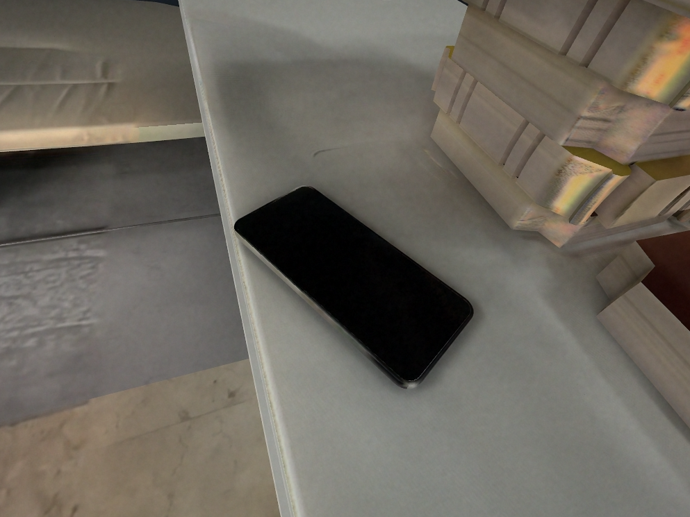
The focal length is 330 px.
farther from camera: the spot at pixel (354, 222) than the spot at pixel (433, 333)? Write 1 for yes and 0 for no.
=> 1
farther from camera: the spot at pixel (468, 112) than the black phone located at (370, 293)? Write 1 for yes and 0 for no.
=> 1
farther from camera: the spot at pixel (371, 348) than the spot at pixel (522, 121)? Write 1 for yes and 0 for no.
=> 0
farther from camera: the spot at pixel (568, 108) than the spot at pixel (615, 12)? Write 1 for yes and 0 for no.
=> 1
